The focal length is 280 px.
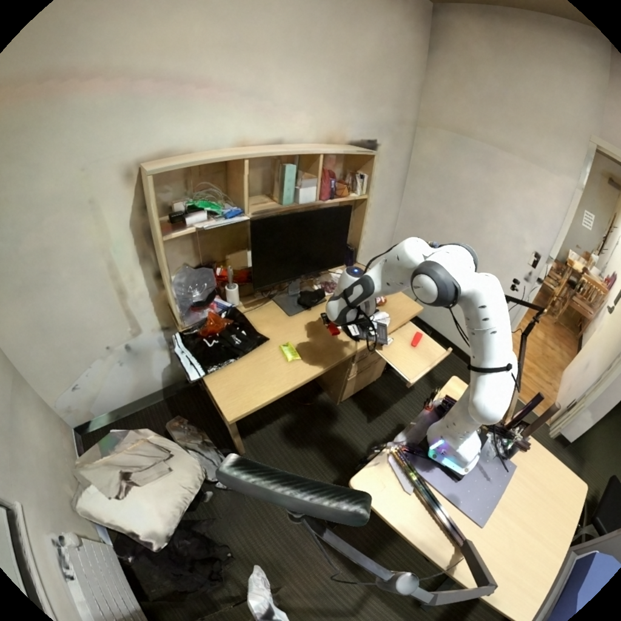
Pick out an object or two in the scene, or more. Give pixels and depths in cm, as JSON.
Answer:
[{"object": "grey cloth", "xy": [142, 458], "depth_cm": 111.5}, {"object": "white pillow", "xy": [134, 516], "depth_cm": 88.9}, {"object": "white box", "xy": [304, 195], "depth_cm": 127.7}, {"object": "black plastic bag", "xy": [198, 360], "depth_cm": 110.2}, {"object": "pullout tray", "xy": [398, 348], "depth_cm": 138.1}, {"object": "drawer", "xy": [369, 376], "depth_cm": 183.3}]

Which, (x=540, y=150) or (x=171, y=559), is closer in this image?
(x=171, y=559)

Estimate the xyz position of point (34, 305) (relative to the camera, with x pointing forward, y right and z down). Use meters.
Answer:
(0.855, -1.309, -0.024)

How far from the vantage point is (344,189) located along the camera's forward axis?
1.44 meters

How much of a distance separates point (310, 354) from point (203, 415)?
101.4 cm

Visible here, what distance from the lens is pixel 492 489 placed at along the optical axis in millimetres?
680

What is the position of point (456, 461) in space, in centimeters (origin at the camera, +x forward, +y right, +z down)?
(72.4, 47.6, 49.0)

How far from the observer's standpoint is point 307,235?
1.24m

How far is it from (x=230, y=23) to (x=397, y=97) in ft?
4.11

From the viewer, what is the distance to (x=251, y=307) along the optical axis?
1421 millimetres

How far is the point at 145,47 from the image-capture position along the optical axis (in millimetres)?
593

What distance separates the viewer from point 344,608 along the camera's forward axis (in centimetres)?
82.8

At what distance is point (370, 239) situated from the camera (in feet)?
7.29

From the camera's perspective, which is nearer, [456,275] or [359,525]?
[359,525]

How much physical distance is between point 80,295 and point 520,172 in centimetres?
263.5

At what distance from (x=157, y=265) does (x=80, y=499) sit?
4.350 ft

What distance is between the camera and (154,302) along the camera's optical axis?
4.384 ft
